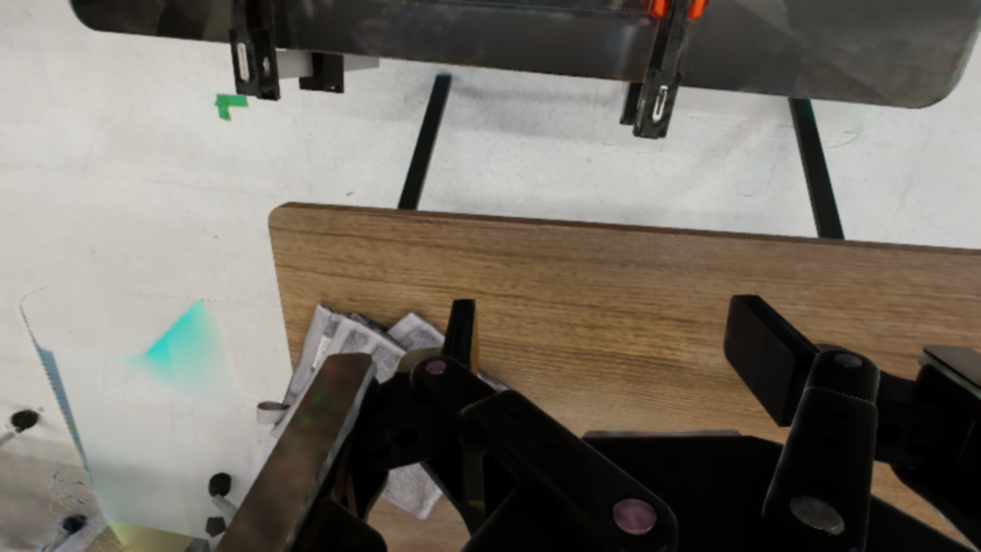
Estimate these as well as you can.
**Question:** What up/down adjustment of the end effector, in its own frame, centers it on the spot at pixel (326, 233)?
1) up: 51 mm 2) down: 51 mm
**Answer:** 2

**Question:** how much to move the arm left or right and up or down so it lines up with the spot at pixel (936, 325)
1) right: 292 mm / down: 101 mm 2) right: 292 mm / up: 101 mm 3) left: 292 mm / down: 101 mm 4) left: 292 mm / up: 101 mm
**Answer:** 1

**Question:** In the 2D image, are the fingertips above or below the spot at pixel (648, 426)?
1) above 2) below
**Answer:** 1

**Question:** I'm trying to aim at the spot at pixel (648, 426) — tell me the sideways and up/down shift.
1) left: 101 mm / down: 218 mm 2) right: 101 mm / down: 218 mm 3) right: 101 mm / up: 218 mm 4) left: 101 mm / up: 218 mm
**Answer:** 2

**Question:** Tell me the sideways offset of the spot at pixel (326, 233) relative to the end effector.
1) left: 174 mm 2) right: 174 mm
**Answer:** 1

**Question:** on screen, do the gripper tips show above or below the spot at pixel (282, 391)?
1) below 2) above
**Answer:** 2

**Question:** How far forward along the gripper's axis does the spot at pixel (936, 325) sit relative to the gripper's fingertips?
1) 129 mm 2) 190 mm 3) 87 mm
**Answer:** 2

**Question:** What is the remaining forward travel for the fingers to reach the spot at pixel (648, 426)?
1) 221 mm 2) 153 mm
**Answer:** 1

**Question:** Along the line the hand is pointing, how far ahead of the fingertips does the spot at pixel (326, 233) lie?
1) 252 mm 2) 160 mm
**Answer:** 1

